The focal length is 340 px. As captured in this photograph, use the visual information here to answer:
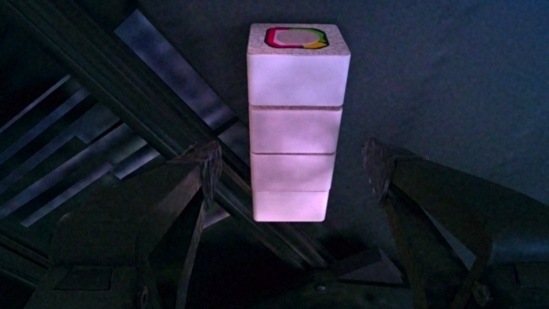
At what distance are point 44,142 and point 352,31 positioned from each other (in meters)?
0.176

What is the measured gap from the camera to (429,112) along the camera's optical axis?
0.178 meters

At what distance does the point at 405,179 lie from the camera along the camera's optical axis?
113mm

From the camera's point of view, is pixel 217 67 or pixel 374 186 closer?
pixel 374 186

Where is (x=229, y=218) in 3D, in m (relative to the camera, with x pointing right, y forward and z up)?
(-0.031, 0.230, -0.044)

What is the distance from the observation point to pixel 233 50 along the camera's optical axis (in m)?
0.157

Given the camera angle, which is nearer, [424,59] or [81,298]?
[81,298]

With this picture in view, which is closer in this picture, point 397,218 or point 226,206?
point 397,218

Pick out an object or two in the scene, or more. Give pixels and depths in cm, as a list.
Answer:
- white segmented block [273, 177]: 15.4 cm

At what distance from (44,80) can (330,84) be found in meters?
0.142

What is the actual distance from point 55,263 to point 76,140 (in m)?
0.133

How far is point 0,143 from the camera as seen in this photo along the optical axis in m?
0.190

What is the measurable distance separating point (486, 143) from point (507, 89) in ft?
0.111

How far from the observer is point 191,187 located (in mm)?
112

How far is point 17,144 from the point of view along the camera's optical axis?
189mm

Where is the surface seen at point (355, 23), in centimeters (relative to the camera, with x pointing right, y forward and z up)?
(3.6, 15.0, 5.8)

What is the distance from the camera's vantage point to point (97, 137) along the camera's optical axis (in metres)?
0.188

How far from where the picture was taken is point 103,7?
14.6 centimetres
